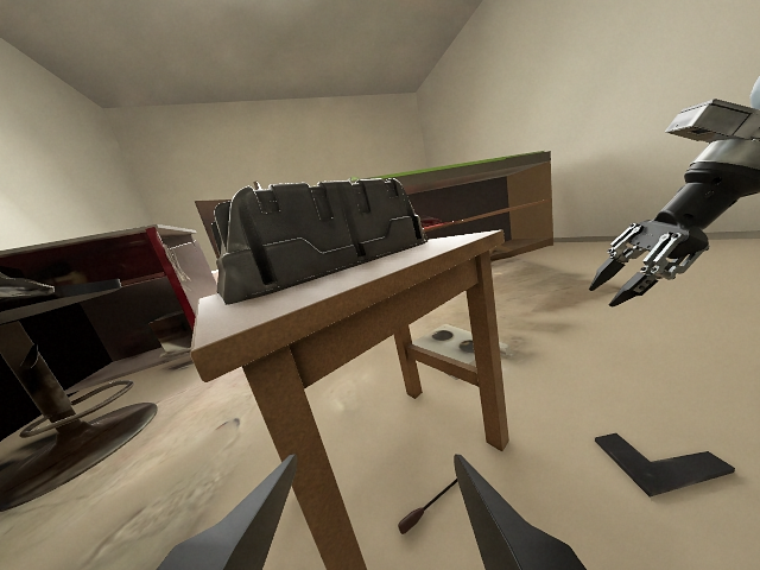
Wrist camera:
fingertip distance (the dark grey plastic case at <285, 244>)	263 millimetres
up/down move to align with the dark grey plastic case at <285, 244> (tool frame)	up by 111 millimetres
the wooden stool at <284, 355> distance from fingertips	132 millimetres
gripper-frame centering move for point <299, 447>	left by 70 millimetres, then down by 85 millimetres
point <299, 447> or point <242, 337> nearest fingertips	point <242, 337>
